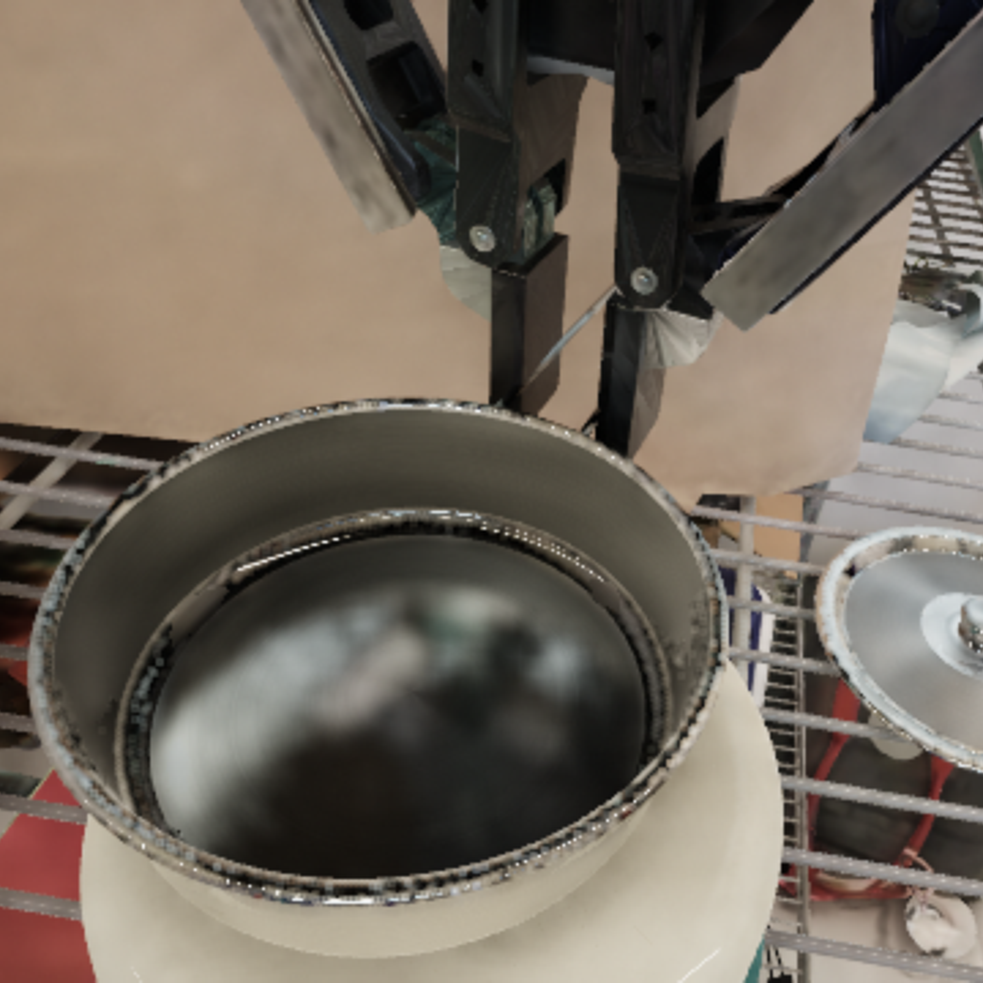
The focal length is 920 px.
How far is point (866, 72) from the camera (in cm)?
27.6
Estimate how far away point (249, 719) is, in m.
0.147
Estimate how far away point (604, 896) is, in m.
0.142
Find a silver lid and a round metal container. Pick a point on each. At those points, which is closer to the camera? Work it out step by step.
Silver lid: at (965, 653), depth ≈ 26.5 cm
Round metal container: at (506, 626), depth ≈ 16.8 cm
Compare the depths: 16.8 < 26.5
Closer: round metal container
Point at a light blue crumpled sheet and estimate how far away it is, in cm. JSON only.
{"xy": [902, 400], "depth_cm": 33.5}
